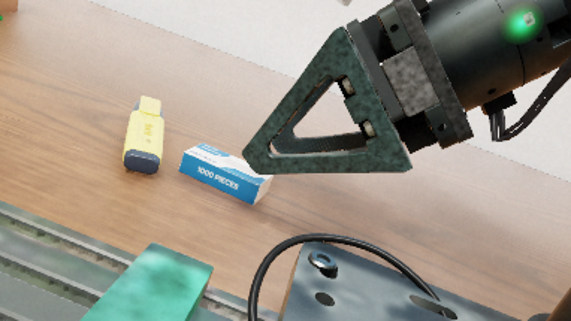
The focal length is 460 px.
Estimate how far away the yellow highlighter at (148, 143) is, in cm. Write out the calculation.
Real size: about 2.2 cm
Opposite edges: (125, 139), (162, 146)
Size in the image = sqrt((162 - 125)^2 + (146 - 139)^2) = 38 px
Depth = focal length * real size / size in the image = 460 * 2.2 / 38 = 26.6 cm
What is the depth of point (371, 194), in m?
0.381
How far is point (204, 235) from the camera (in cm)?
23.1
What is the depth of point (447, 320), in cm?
14.1
